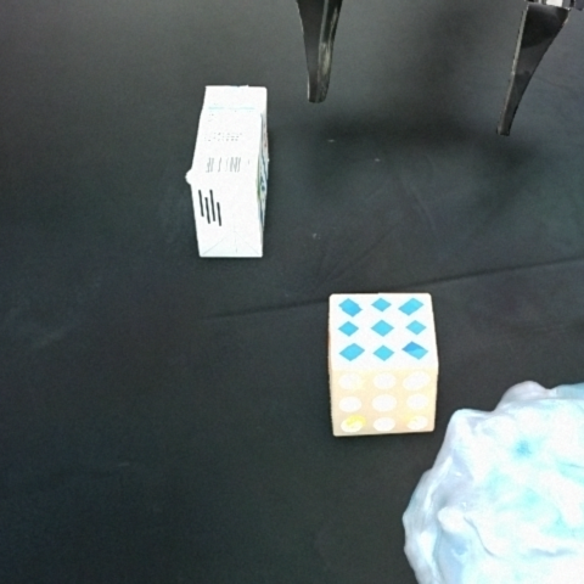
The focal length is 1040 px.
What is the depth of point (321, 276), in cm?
67.2
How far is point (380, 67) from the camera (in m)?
0.858
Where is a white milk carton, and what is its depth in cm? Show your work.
Pixel: (237, 138)
Edge pixels: (221, 256), (232, 86)
Span in pixels = √((232 - 221)² + (256 - 86)²) = 170 px
Physical span ≈ 12.0 cm
Depth = focal length × physical span / span in pixels = 1040 × 12.0 / 170 = 73.4 cm
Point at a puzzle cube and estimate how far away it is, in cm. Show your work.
Pixel: (377, 358)
Edge pixels: (383, 294), (383, 432)
Span in pixels = 432 - 294 = 138 px
Physical span ≈ 7.6 cm
Depth = focal length × physical span / span in pixels = 1040 × 7.6 / 138 = 57.3 cm
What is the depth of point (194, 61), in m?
0.857
